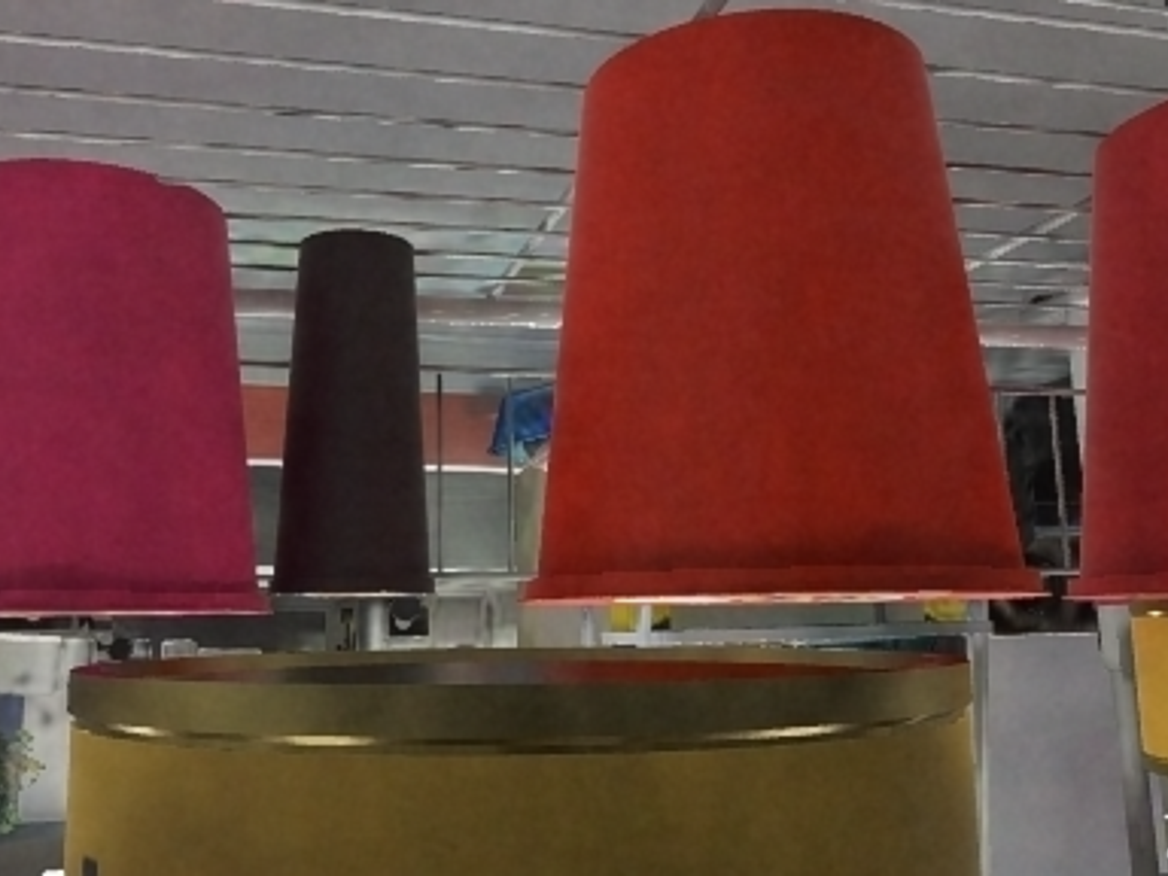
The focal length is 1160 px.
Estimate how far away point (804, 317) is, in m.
0.212
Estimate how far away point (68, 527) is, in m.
0.275
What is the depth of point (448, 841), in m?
0.065
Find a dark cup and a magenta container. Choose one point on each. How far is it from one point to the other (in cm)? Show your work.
Dark cup: at (378, 485), depth: about 33.9 cm
Magenta container: at (25, 488), depth: about 27.5 cm
Offset in the image plane: about 7.6 cm
Depth offset = 33.9 - 27.5 = 6.4 cm
Distance = sqrt(offset in the image plane^2 + depth offset^2) = sqrt(7.6^2 + 6.4^2) = 9.9 cm
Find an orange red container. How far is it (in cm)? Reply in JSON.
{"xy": [728, 326], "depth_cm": 21.5}
